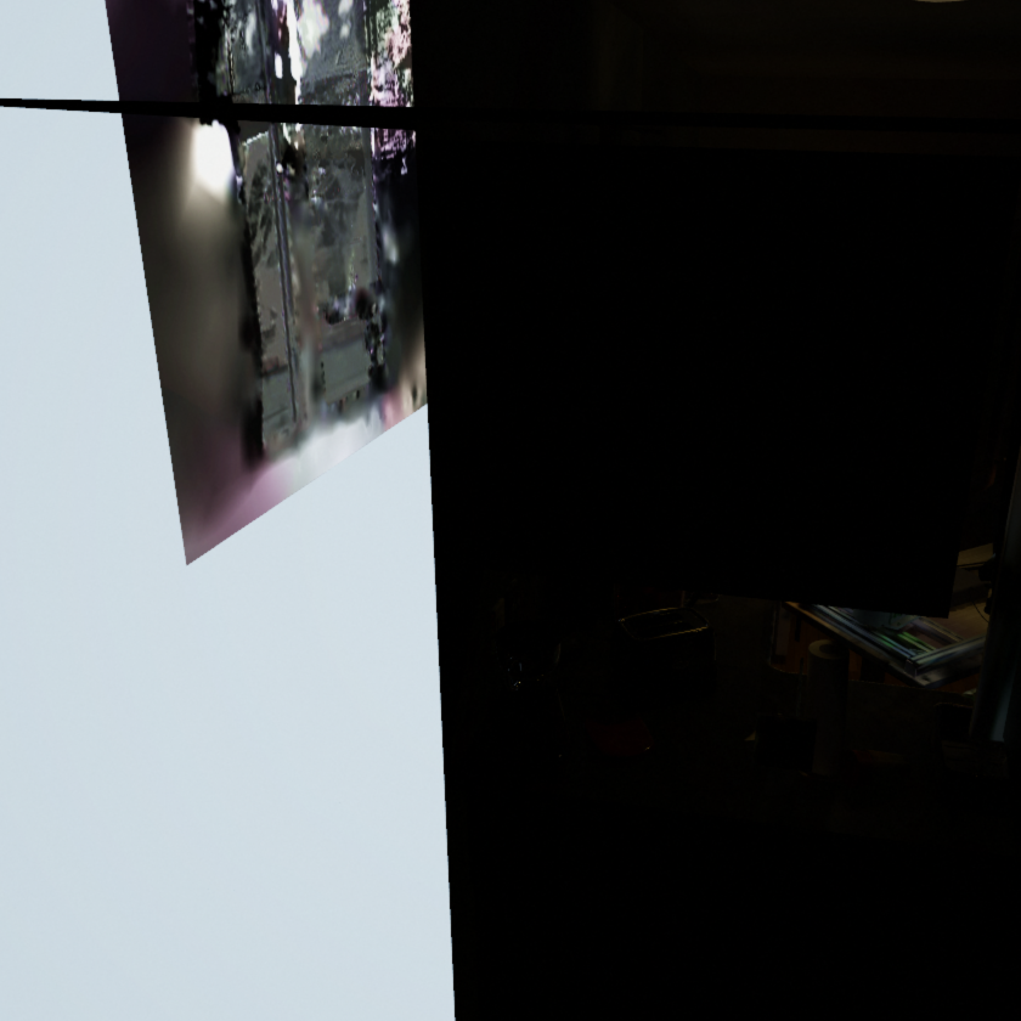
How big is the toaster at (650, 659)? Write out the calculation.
Physical size ≈ 26.3 cm
Edge pixels: (609, 659), (716, 659)
Size in the image = 716 − 609 = 107 px
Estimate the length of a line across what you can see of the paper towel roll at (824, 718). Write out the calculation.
Physical size ≈ 29.0 cm
Edge pixels: (821, 774), (829, 640)
Size in the image = √((829 − 821)² + (774 − 640)²) = 134 px
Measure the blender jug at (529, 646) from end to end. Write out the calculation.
Physical size ≈ 15.1 cm
Edge pixels: (526, 620), (534, 689)
Size in the image = √((534 − 526)² + (689 − 620)²) = 69 px
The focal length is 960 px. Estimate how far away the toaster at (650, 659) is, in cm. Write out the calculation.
Depth = focal length × physical size ÷ size in the image = 960 × 26.3 ÷ 107 = 236.0 cm
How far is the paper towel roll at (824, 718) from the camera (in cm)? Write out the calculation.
Depth = focal length × physical size ÷ size in the image = 960 × 29.0 ÷ 134 = 207.8 cm
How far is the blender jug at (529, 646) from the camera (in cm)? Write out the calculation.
Depth = focal length × physical size ÷ size in the image = 960 × 15.1 ÷ 69 = 210.1 cm
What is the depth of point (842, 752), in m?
2.07
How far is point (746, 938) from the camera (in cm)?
210.2
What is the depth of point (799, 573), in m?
1.71
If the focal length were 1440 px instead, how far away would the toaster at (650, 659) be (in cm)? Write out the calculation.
Depth = focal length × physical size ÷ size in the image = 1440 × 26.3 ÷ 107 = 353.9 cm
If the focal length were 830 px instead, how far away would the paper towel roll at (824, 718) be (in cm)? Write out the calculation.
Depth = focal length × physical size ÷ size in the image = 830 × 29.0 ÷ 134 = 179.6 cm
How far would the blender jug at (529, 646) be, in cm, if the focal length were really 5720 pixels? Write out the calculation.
Depth = focal length × physical size ÷ size in the image = 5720 × 15.1 ÷ 69 = 1251.8 cm
